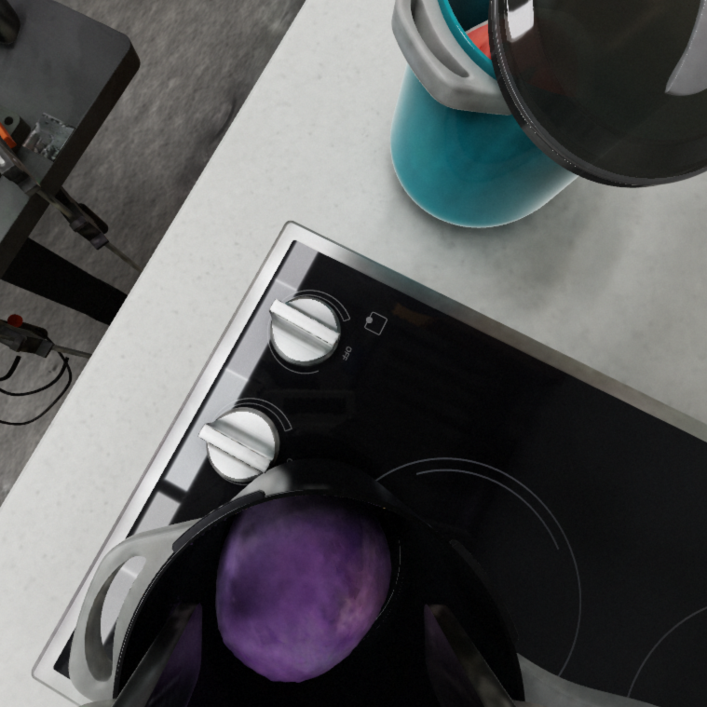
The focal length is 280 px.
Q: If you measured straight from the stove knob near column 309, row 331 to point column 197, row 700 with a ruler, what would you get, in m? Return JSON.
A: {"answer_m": 0.159}
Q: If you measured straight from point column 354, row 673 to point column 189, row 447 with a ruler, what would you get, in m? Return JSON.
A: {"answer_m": 0.141}
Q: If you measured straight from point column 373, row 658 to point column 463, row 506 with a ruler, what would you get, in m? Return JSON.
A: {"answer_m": 0.089}
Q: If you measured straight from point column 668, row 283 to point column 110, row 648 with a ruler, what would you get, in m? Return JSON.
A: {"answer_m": 0.394}
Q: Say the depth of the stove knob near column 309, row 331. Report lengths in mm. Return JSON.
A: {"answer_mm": 146}
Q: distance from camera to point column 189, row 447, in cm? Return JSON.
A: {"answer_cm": 14.0}
